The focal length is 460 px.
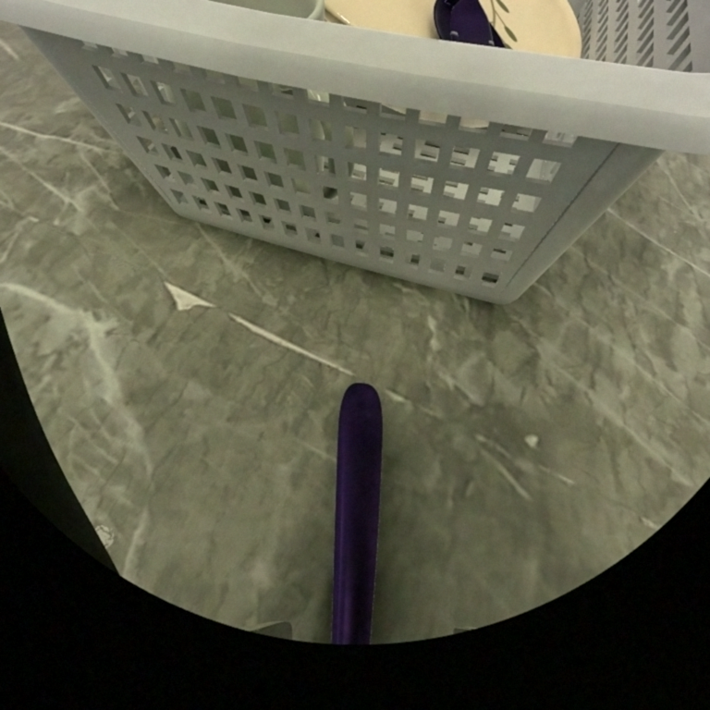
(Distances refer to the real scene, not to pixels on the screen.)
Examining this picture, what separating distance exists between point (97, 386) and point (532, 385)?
0.180 metres

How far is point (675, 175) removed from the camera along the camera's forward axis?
10.75 inches

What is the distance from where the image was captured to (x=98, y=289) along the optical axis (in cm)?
21.4

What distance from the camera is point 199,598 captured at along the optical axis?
0.150 m

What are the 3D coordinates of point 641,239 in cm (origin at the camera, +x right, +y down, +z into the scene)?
(15.1, -6.1, 24.4)

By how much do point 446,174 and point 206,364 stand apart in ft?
0.395

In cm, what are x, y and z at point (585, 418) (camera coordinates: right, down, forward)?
(9.4, 2.6, 18.9)

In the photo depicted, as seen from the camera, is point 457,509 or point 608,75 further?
point 457,509

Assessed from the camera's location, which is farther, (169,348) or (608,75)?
(169,348)

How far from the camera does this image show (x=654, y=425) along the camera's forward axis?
188 mm

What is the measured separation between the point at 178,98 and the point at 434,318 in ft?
0.433

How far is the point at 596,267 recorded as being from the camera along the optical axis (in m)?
0.232

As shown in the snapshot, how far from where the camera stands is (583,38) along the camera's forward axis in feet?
0.962

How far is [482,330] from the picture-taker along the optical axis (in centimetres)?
21.0

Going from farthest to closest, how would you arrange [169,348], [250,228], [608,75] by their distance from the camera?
[250,228] → [169,348] → [608,75]

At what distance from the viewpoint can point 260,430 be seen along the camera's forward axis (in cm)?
18.1

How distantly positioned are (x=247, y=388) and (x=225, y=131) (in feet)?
0.319
